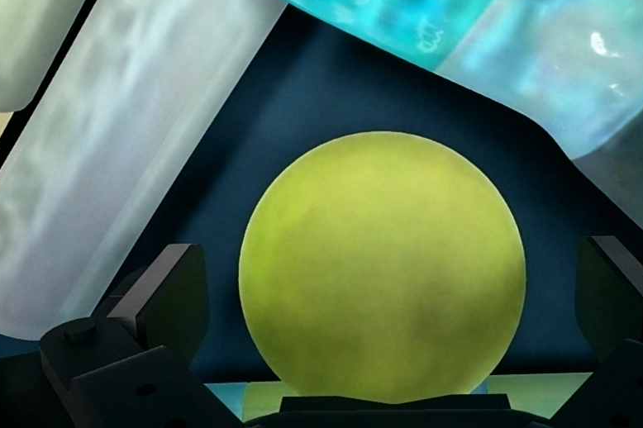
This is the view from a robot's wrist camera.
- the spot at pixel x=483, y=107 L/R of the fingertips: right
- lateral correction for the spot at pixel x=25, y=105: left
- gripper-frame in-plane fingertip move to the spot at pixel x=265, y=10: 1.1 in left, 2.4 in up
